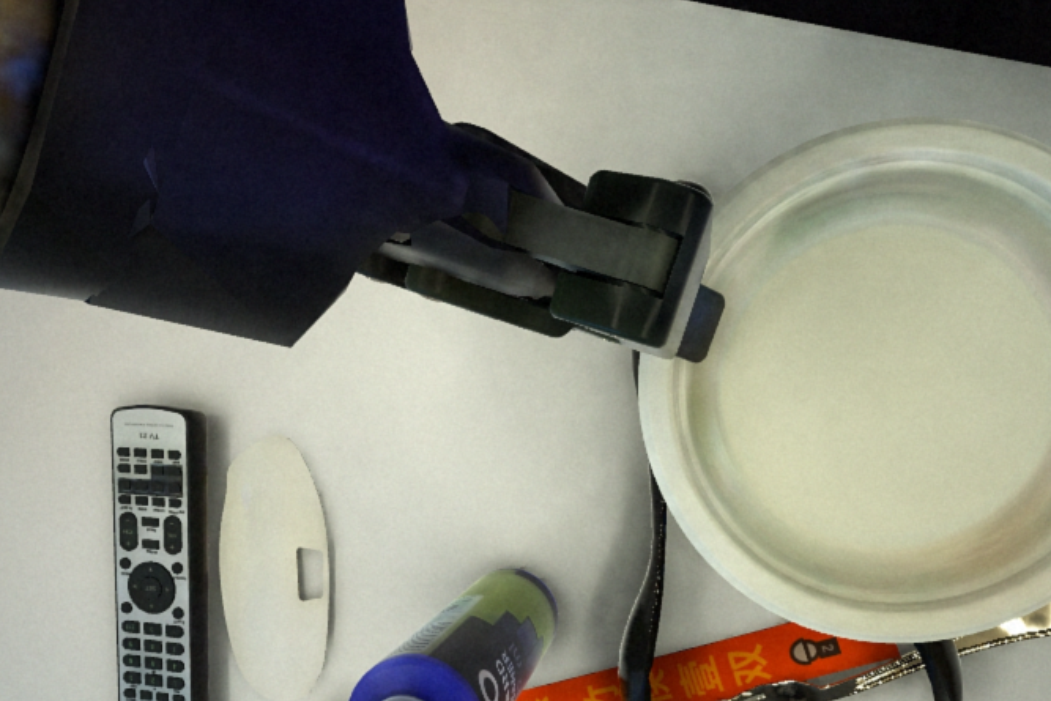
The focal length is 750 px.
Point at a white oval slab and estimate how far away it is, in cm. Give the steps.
Location: (256, 624)
Opposite edges: (274, 436), (274, 699)
Span in the image = 699 - 436 = 263 px
Real span ≈ 14.9 cm
Distance from the camera = focal length · real span / span in the image = 750 · 14.9 / 263 = 42.5 cm
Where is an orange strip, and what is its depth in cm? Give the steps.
Location: (813, 651)
Opposite edges: (762, 630), (775, 681)
Span in the image = √((775 - 762)² + (681 - 630)²) = 53 px
Real span ≈ 2.6 cm
Distance from the camera = focal length · real span / span in the image = 750 · 2.6 / 53 = 36.8 cm
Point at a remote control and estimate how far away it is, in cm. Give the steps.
Location: (158, 637)
Opposite edges: (115, 588), (207, 587)
Span in the image = √((207 - 115)² + (588 - 587)²) = 92 px
Real span ≈ 5.1 cm
Distance from the camera = focal length · real span / span in the image = 750 · 5.1 / 92 = 41.6 cm
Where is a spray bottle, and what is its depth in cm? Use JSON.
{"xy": [432, 693], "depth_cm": 25.4}
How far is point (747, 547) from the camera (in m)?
0.23
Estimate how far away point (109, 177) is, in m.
0.10
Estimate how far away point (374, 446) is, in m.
0.40
